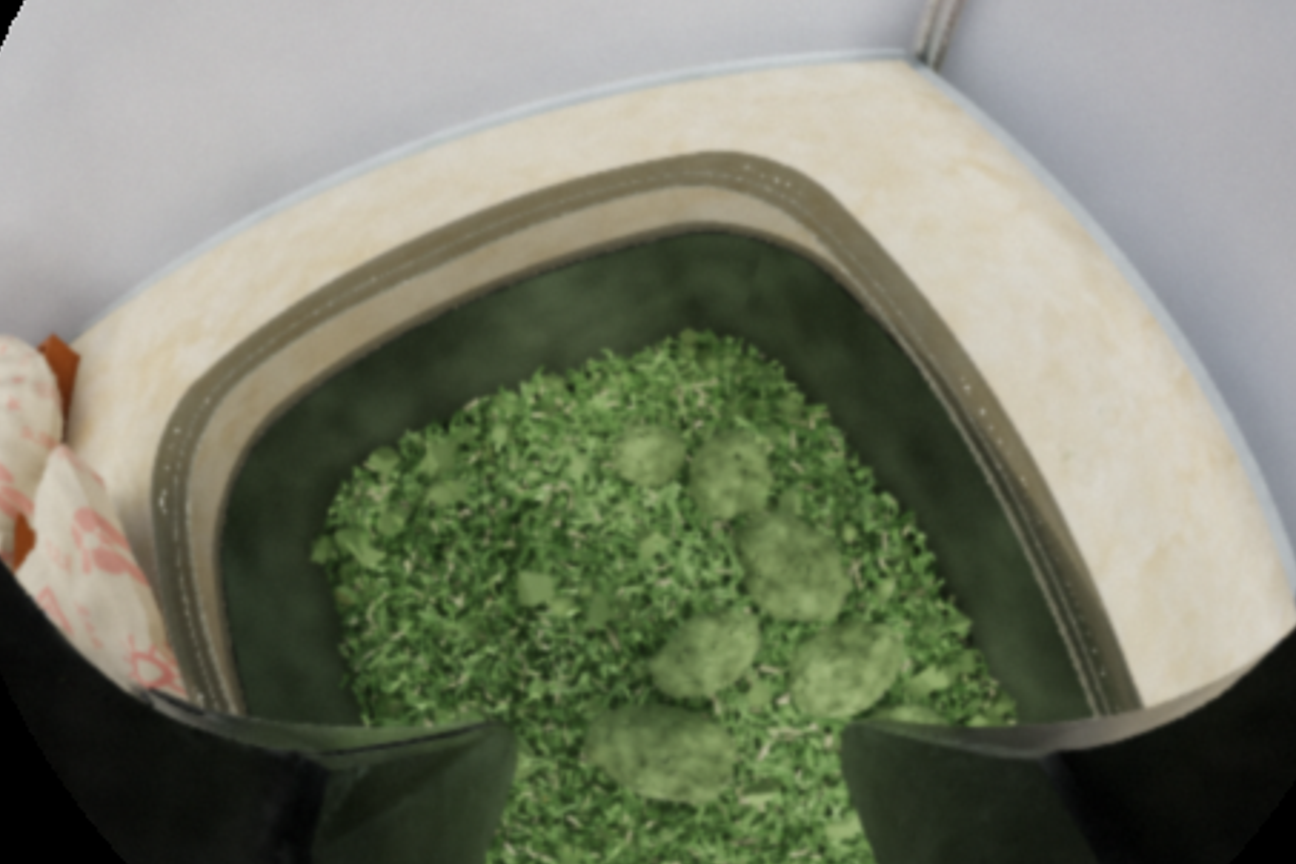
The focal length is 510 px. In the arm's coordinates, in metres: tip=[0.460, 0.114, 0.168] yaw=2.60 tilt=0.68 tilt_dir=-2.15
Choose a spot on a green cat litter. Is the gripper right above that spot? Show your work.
Green cat litter: at (567, 576)
Going straight down, the gripper lands at: (673, 682)
Offset right in the image ≈ -0.039 m
Offset up in the image ≈ 0.037 m
Image right, in the arm's axes = (cos(yaw), sin(yaw)) = (cos(2.60), sin(2.60)) = (-0.857, 0.516)
Image up, in the arm's axes = (-sin(yaw), cos(yaw)) = (-0.516, -0.857)
Move = offset right * image right + offset up * image up = -0.039 * (-0.857, 0.516) + 0.037 * (-0.516, -0.857) = (0.014, -0.052) m
New position = tip + move = (0.460, 0.114) + (0.014, -0.052) = (0.474, 0.062) m
Distance to move = sqrt(0.014^2 + (-0.052)^2) = 0.054 m
Lined up (within 0.02 m)? 0.054 >= 0.02, so no
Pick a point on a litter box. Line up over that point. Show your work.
Litter box: at (693, 264)
Going straight down, the gripper lands at: (673, 682)
Offset right in the image ≈ 0.008 m
Offset up in the image ≈ 0.152 m
Image right, in the arm's axes = (cos(yaw), sin(yaw)) = (cos(2.60), sin(2.60)) = (-0.857, 0.516)
Image up, in the arm's axes = (-sin(yaw), cos(yaw)) = (-0.516, -0.857)
Move = offset right * image right + offset up * image up = 0.008 * (-0.857, 0.516) + 0.152 * (-0.516, -0.857) = (-0.085, -0.126) m
New position = tip + move = (0.460, 0.114) + (-0.085, -0.126) = (0.375, -0.012) m
Distance to move = sqrt((-0.085)^2 + (-0.126)^2) = 0.152 m
Lined up before moving (within 0.02 m)? 0.152 >= 0.02, so no
